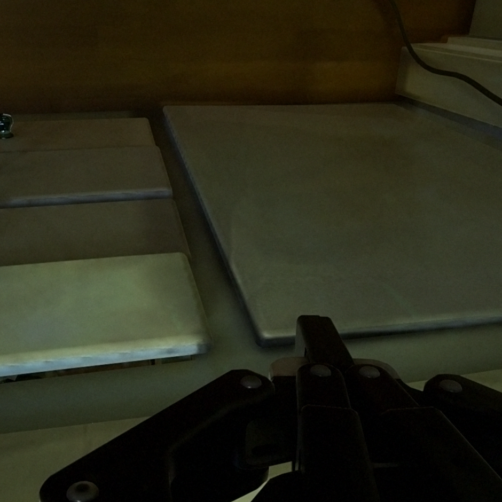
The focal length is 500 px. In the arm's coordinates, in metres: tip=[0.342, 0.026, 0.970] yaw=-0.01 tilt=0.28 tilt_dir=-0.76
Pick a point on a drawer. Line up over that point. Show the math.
Drawer: pixel (146, 289)
Going straight down, the gripper lands at: (141, 59)
Offset right in the image ≈ -0.048 m
Offset up in the image ≈ -0.081 m
Image right, in the arm's axes = (cos(yaw), sin(yaw)) = (cos(-0.01), sin(-0.01)) = (1.000, -0.010)
Image up, in the arm's axes = (-sin(yaw), cos(yaw)) = (0.010, 1.000)
Move = offset right * image right + offset up * image up = -0.048 * (1.000, -0.010) + (-0.081) * (0.010, 1.000) = (-0.049, -0.081) m
Goal = tip + move = (0.342, 0.026) + (-0.049, -0.081) = (0.293, -0.055) m
Distance to move = sqrt((-0.049)^2 + (-0.081)^2) = 0.095 m
Lined up before moving (within 0.02 m)? 0.095 >= 0.02, so no
